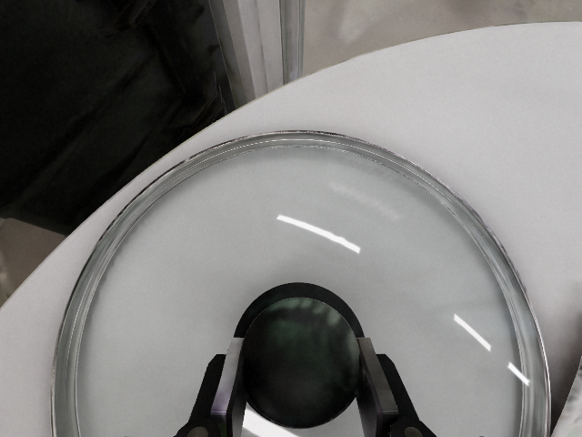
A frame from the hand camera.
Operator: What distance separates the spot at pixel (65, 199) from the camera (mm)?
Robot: 328 millimetres
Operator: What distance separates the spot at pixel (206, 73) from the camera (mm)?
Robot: 468 millimetres
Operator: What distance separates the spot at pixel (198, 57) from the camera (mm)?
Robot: 436 millimetres
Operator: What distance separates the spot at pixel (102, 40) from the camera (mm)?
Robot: 288 millimetres
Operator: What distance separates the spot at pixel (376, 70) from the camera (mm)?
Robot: 219 millimetres
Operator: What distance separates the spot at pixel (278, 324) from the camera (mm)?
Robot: 114 millimetres
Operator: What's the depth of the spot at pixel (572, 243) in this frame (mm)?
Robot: 184 millimetres
